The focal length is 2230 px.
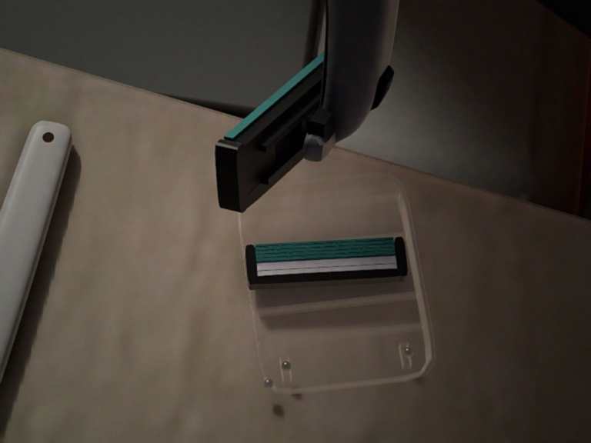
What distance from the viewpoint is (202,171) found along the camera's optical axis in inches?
22.58

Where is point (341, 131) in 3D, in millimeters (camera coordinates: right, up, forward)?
(7, 13, 328)

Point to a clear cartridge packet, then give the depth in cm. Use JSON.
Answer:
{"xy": [357, 314], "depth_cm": 55.8}

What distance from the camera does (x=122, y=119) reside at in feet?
1.90

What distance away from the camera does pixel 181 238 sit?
1.854ft

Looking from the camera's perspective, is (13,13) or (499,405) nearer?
(499,405)

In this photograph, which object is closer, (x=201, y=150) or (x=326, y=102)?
(x=326, y=102)

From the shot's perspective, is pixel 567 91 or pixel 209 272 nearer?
pixel 209 272

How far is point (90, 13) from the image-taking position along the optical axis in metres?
1.06

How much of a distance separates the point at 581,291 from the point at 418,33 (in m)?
0.52

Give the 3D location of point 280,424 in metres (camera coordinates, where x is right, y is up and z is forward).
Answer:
(-0.004, -0.050, 0.546)

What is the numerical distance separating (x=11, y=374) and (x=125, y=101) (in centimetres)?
8.1

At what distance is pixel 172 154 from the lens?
1.886 feet

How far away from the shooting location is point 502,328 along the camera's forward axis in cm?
56.0

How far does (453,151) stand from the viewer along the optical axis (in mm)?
1047

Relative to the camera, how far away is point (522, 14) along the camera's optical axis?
3.545 feet

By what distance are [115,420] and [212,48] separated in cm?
52.7

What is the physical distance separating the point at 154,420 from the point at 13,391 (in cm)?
3.5
